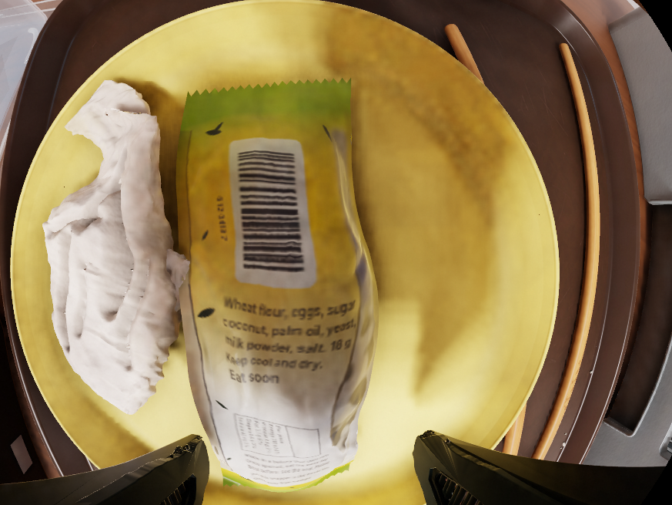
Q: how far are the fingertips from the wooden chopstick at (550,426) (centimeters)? approx. 12.7 cm
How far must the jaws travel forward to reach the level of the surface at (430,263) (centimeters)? approx. 2.0 cm
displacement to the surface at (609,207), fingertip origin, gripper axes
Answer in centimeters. right: 15.6 cm; up: 8.2 cm; forward: 2.5 cm
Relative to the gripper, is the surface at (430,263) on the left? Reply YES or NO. NO
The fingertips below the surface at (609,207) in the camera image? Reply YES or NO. YES
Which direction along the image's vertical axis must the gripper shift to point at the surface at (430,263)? up
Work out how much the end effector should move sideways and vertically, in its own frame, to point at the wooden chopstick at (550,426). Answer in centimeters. right: 12.2 cm; down: 3.1 cm
